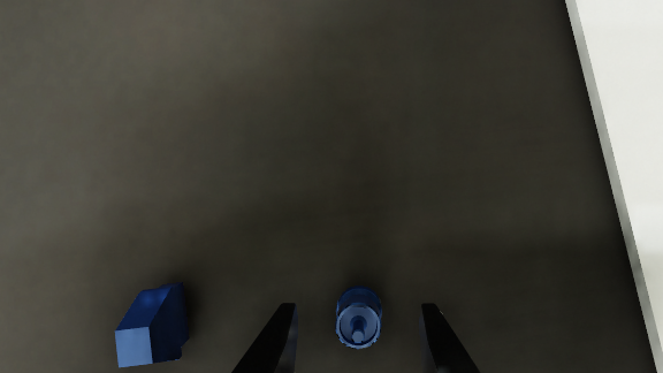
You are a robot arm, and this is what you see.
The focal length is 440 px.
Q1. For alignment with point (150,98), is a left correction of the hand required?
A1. Yes.

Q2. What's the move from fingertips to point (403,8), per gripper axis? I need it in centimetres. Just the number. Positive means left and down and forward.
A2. -1.4, -7.3, +6.3

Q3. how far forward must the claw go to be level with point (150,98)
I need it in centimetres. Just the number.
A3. 4.7

